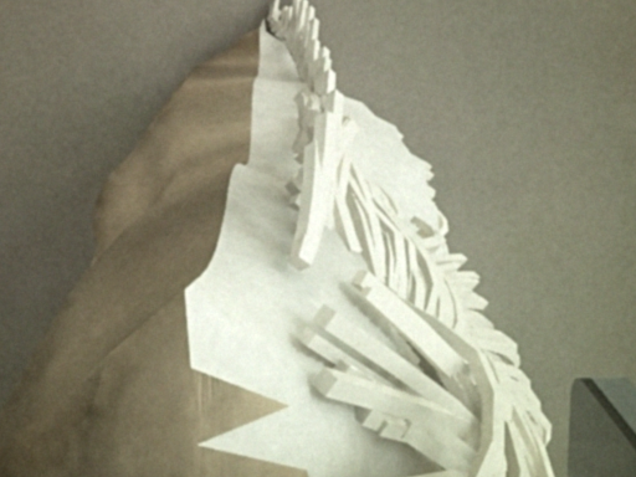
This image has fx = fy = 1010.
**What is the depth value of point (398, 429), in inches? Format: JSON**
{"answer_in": 6.2}

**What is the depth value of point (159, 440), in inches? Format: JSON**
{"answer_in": 5.1}

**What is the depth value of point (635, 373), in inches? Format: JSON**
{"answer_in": 25.1}

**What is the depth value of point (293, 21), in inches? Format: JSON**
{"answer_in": 18.9}

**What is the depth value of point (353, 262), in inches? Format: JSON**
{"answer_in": 8.1}

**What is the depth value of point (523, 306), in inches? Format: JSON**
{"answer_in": 23.9}

